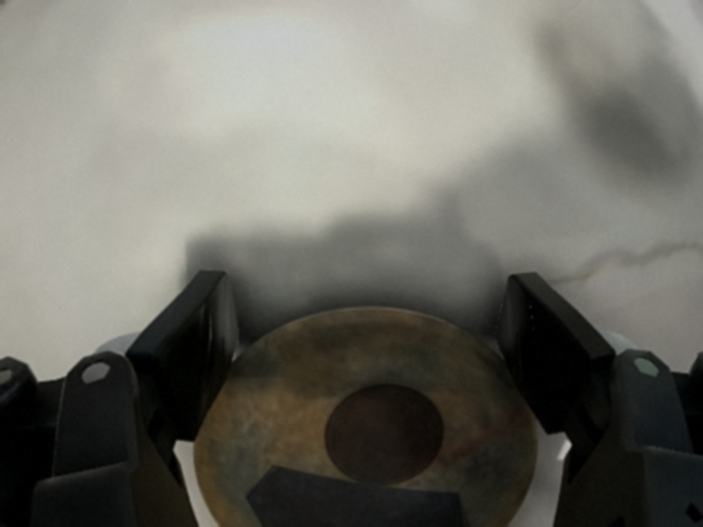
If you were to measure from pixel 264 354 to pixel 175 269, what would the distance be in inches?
1.45

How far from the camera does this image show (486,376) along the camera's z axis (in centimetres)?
7.8

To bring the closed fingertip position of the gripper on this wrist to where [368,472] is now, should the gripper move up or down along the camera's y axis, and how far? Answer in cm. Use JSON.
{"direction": "down", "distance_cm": 4.6}

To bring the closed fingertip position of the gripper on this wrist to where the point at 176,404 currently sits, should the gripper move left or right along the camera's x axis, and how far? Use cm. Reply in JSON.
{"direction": "left", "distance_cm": 3.6}

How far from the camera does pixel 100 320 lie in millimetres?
88

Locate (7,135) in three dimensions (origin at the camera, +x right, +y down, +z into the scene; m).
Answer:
(-0.150, -0.056, 0.089)

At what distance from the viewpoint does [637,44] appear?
92 millimetres

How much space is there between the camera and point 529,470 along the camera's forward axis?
0.078m

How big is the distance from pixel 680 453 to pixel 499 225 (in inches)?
2.97

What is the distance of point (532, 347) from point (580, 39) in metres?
0.117

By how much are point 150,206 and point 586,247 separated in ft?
0.436

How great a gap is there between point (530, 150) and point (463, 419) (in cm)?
7.9

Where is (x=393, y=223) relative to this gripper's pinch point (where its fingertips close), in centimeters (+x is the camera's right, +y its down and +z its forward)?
(0.6, -1.8, -0.3)

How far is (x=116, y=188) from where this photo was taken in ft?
0.291

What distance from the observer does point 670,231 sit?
0.296 feet

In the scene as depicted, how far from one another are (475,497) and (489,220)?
0.079 meters

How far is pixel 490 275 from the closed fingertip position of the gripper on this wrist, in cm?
3.4

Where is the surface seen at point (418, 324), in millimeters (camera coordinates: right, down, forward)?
(16, 14, 79)

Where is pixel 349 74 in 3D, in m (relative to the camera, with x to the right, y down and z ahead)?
(-0.001, -0.055, 0.090)

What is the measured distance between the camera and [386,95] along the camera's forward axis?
90mm

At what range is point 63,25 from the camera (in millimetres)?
90

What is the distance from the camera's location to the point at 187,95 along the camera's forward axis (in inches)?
3.52
